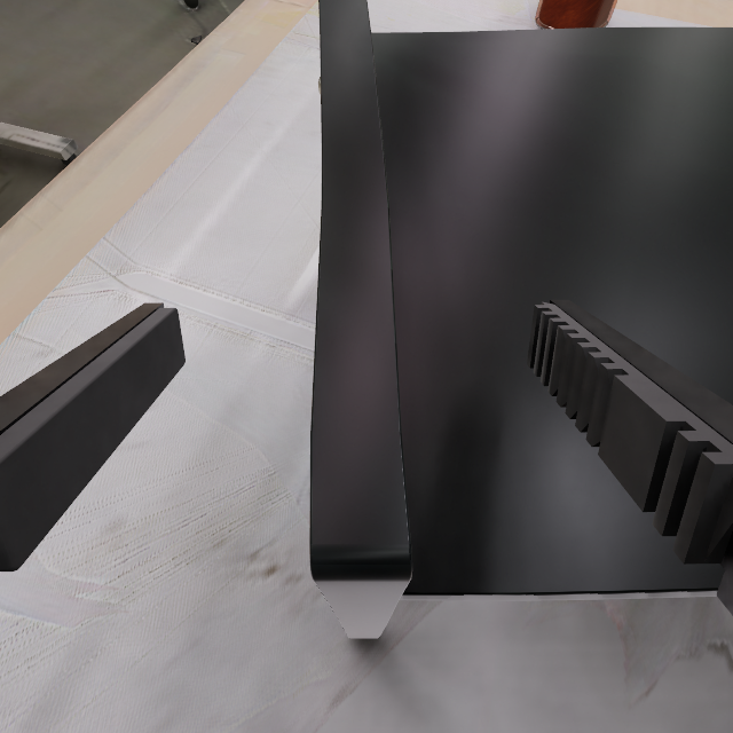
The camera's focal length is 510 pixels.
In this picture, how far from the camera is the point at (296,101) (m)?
0.43
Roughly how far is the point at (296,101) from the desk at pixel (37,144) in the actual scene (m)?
1.25
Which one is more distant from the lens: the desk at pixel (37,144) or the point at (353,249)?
desk at pixel (37,144)
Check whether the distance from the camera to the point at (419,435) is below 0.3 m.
Yes
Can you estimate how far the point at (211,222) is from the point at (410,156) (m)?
0.23
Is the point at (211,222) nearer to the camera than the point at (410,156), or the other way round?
point at (410,156)
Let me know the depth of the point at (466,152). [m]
0.16
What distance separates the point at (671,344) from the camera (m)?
0.12
